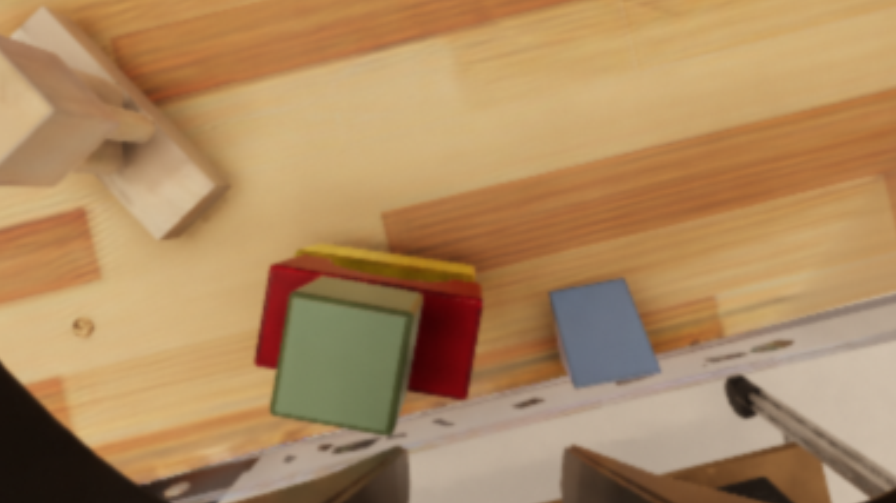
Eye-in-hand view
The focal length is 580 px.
the wooden cube block at (22, 142) horizontal offset from tool tip: 12.1 cm left
planar fingertip move to the green block at (365, 360): 2.7 cm left / 0.8 cm up
point (819, 203) side-to-side offset relative to the gripper: 13.0 cm right
fingertip-to-point (586, 210) displacement: 4.1 cm right / 0.0 cm up / 11.6 cm forward
lateral correction for the wooden plank at (172, 165): Left
point (41, 334) left-right relation to gripper: Left
the wooden cube block at (22, 142) offset above or below gripper aim (wrist camera): 4.7 cm up
TCP to the wooden cube block at (22, 142) along tool axis: 6.1 cm
